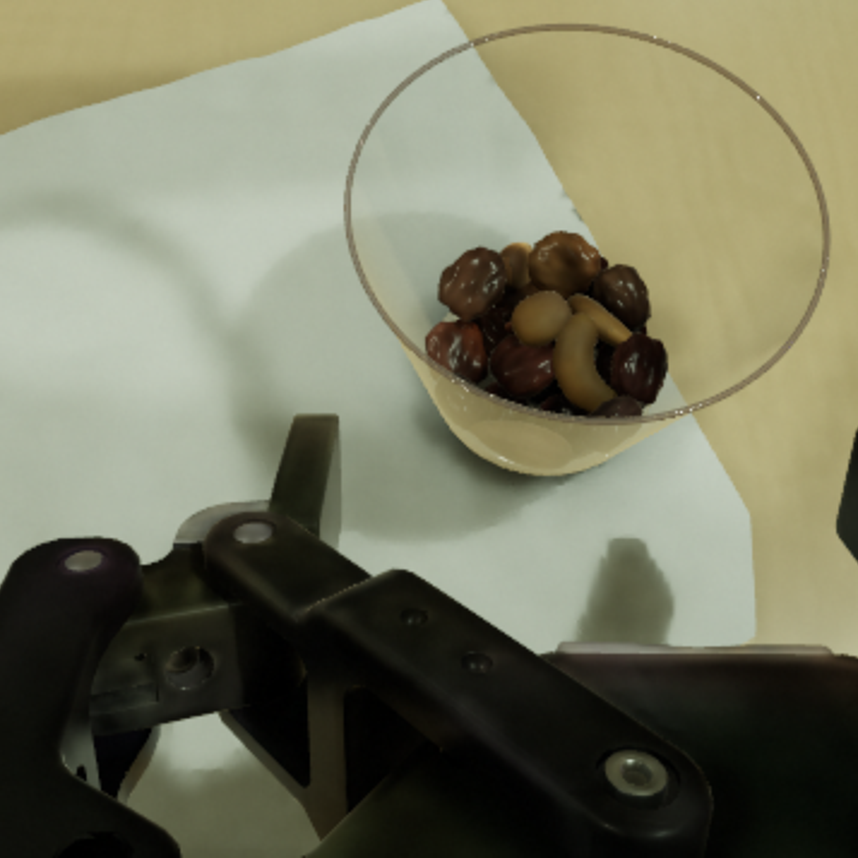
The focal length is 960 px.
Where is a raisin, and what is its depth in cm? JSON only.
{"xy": [611, 294], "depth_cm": 22.4}
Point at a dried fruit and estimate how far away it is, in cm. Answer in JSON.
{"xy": [534, 368], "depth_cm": 21.8}
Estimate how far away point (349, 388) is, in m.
0.231
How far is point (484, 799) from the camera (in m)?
0.080
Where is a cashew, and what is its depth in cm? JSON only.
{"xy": [570, 373], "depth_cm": 21.6}
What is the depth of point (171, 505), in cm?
21.9
